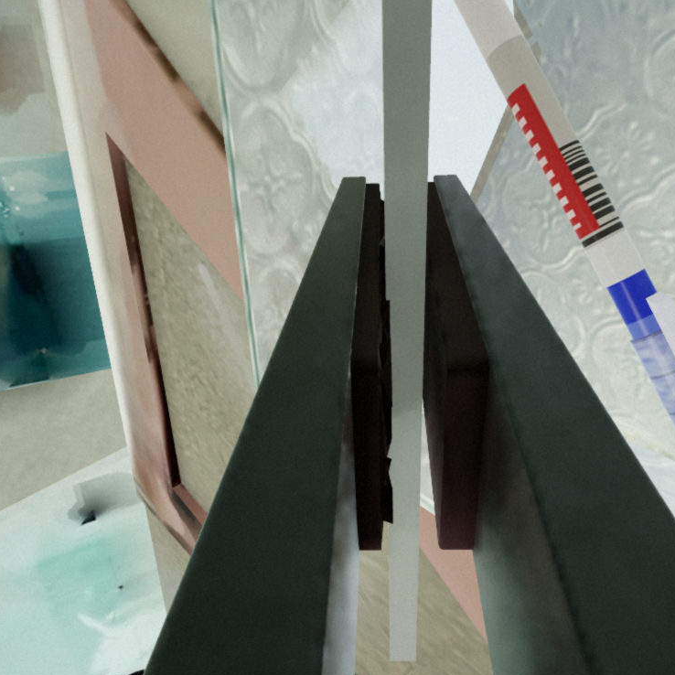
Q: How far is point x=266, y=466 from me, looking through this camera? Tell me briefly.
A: Approximately 3.3 cm.
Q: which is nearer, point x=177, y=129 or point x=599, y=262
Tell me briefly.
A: The nearer one is point x=599, y=262.
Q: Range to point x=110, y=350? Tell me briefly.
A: About 46.1 cm.
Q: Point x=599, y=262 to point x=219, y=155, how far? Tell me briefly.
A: roughly 17.6 cm
